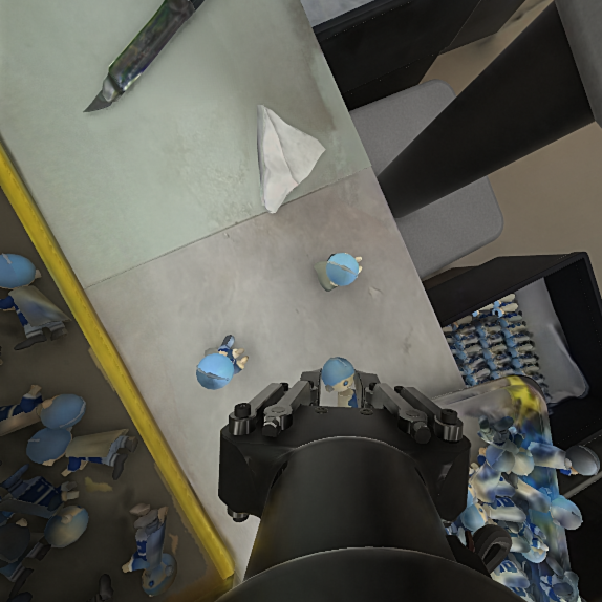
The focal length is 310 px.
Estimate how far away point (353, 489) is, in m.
0.07
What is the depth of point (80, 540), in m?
0.24
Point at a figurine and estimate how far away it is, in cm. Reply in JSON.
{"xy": [21, 501], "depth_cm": 21.0}
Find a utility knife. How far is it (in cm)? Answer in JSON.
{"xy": [152, 33], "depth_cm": 23.6}
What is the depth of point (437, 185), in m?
0.57
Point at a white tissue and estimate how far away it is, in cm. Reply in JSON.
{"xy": [284, 141], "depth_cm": 26.5}
